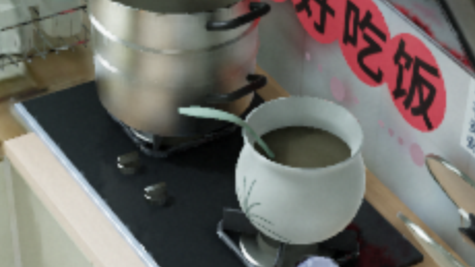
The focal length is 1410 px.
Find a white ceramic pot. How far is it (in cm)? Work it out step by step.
Location: (294, 203)
Endpoints: (300, 97), (300, 243)
Size in the image = 243 - 97 = 146 px
True size ≈ 25.3 cm
Distance from the camera = focal length × true size / size in the image = 1410 × 25.3 / 146 = 244.3 cm
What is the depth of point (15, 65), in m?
2.796
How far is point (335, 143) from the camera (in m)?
2.399
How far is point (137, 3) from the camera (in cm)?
252.4
